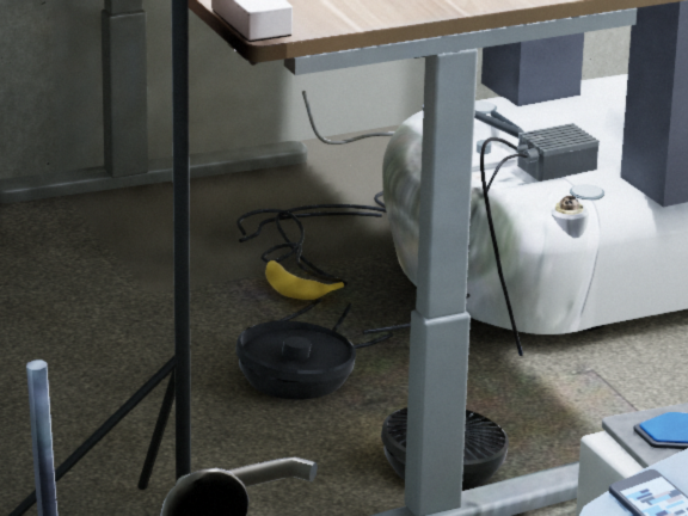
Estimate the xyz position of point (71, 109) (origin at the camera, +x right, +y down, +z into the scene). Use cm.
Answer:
(-54.7, -29.8, 516.8)

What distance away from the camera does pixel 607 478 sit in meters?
3.706

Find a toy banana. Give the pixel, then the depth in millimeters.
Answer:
[293, 283], 4740 millimeters

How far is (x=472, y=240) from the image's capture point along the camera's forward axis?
4.521 metres

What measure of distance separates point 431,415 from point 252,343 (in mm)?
644

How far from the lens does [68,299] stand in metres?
4.744

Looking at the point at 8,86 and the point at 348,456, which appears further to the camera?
the point at 8,86

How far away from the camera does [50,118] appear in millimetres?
5158

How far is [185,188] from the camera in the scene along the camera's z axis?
371.2 cm

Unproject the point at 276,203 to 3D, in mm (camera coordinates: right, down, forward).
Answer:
(-135, -108, 5140)

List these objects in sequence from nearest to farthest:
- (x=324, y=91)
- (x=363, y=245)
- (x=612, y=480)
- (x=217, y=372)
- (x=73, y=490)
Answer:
(x=612, y=480)
(x=73, y=490)
(x=217, y=372)
(x=363, y=245)
(x=324, y=91)

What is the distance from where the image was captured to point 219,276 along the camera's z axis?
190.59 inches

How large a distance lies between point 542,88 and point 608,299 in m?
0.521

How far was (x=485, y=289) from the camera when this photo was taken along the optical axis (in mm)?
4559

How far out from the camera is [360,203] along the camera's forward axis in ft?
16.889

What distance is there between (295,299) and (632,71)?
0.763m

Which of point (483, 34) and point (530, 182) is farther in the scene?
point (530, 182)

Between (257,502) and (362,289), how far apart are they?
0.783 meters
